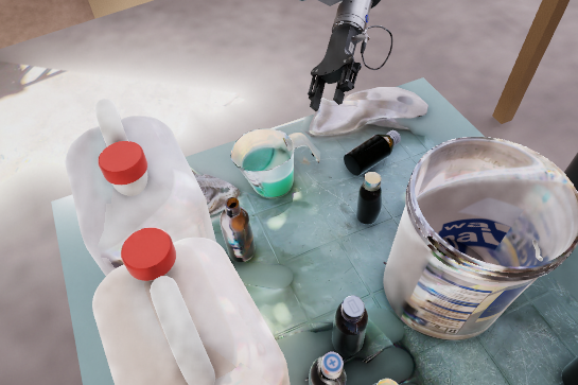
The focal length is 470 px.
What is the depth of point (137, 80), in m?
2.256
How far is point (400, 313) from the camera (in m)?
0.702
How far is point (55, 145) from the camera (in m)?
1.981
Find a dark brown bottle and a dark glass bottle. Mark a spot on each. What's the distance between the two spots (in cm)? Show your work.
Dark brown bottle: pixel (342, 334), depth ≈ 62.1 cm
Dark glass bottle: pixel (382, 147), depth ≈ 87.9 cm
Difference in the image plane ≈ 28.5 cm
Depth difference = 87.9 − 62.1 = 25.8 cm
Total distance = √(difference in the image plane² + depth difference²) = √(28.5² + 25.8²) = 38.4 cm
